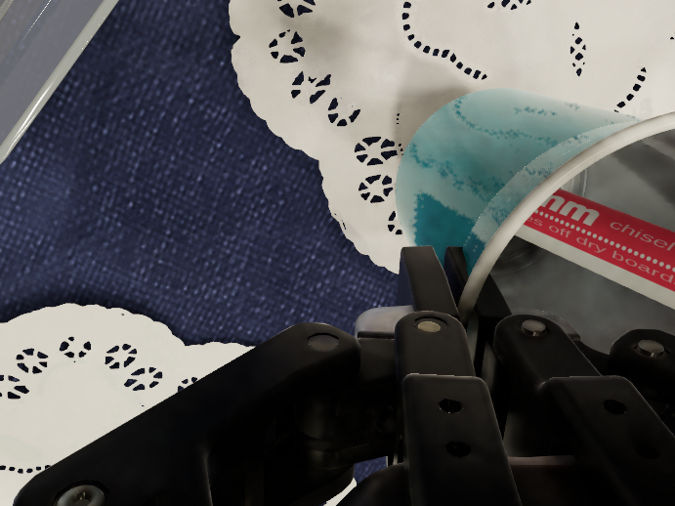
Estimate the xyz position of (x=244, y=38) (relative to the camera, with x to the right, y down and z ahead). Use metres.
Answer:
(-0.033, -0.075, 0.261)

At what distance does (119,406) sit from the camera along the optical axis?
31.7cm

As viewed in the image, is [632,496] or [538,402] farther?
[538,402]

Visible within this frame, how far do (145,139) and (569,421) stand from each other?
215mm

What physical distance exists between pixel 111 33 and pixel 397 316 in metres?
0.172

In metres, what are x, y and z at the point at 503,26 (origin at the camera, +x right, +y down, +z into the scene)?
(0.061, -0.083, 0.276)

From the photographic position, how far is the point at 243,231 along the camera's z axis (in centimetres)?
29.8

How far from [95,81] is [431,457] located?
0.219m

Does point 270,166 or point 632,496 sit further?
point 270,166

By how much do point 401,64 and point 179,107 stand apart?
8.4 cm

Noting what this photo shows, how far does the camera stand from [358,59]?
0.273 meters

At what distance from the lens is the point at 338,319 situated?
0.320 m

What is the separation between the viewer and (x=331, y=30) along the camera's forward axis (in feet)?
0.879

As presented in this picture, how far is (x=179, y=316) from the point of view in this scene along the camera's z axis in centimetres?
30.8

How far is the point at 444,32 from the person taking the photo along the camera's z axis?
0.895ft

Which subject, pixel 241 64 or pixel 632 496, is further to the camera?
pixel 241 64

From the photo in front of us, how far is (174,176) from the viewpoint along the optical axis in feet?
0.932
